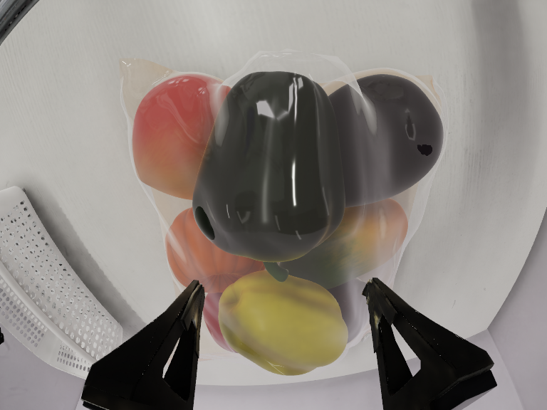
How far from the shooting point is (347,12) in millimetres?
136

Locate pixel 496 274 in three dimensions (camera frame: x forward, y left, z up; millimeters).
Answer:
(279, -349, -109)

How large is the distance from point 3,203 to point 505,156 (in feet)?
1.76

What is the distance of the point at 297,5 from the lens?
0.445 ft

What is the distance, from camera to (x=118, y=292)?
0.29 m

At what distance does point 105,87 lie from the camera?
6.36 inches

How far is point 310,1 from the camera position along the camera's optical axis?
134 millimetres

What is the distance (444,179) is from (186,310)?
0.769 feet

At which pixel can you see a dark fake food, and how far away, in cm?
(201, 215), 9.7 cm

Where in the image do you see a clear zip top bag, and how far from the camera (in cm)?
[327, 162], 7.3 cm

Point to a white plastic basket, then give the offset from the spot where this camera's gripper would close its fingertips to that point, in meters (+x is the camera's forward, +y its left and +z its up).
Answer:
(7, 203), offset (0.038, 0.298, 0.048)

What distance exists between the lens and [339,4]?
0.439 feet

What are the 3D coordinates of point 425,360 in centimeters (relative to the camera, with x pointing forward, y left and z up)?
(6.9, -5.5, -5.7)

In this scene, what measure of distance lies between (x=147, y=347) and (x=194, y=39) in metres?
0.18

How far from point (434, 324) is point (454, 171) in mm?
177

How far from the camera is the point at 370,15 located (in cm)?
13.6

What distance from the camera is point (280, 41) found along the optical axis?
0.15 m

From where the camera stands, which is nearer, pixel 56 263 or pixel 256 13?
pixel 256 13

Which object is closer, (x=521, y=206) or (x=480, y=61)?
(x=480, y=61)

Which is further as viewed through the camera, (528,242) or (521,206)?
(528,242)
